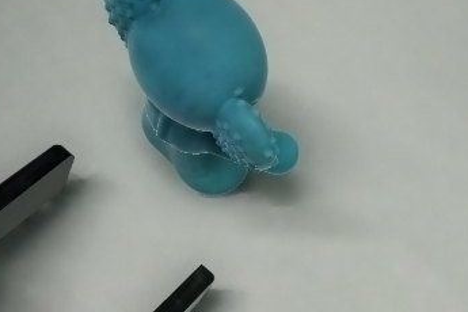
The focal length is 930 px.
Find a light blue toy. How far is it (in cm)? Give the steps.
Pixel: (187, 86)
Edge pixels: (138, 84), (262, 42)
Apparent size = √((262 − 138)² + (84 − 42)²) = 131 px
Physical size ≈ 3.9 cm
Depth = focal length × physical size / apparent size = 930 × 3.9 / 131 = 27.7 cm
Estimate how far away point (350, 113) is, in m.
0.35
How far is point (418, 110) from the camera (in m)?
0.35
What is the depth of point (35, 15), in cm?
34.5
